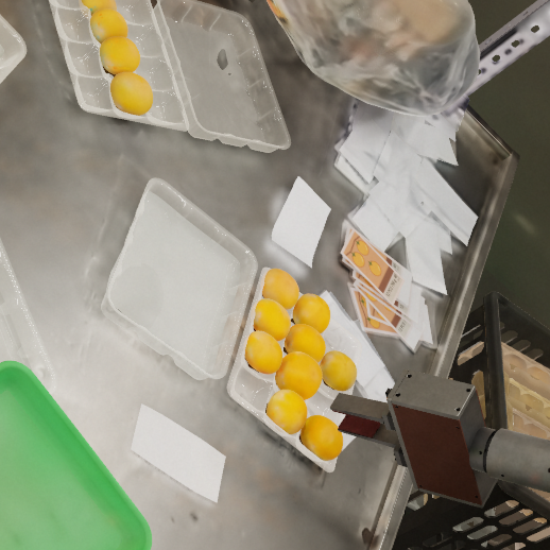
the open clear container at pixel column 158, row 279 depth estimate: 189 cm
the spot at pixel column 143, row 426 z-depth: 176 cm
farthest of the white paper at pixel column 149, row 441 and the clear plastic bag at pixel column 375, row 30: the clear plastic bag
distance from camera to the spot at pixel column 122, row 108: 196 cm
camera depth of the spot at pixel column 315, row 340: 195 cm
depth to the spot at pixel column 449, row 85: 223 cm
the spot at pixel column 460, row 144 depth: 249 cm
